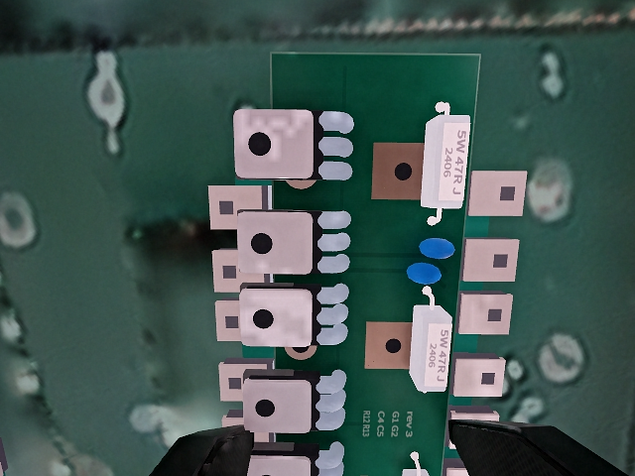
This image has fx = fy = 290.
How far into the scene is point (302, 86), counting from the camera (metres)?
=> 0.067 m
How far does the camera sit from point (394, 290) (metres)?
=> 0.075 m
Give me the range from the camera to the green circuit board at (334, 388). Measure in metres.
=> 0.073 m
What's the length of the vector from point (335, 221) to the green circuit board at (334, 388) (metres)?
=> 0.042 m
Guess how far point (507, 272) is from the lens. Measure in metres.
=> 0.099 m
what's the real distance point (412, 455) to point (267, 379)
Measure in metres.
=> 0.048 m
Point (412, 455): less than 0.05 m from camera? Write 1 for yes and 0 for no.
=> 0
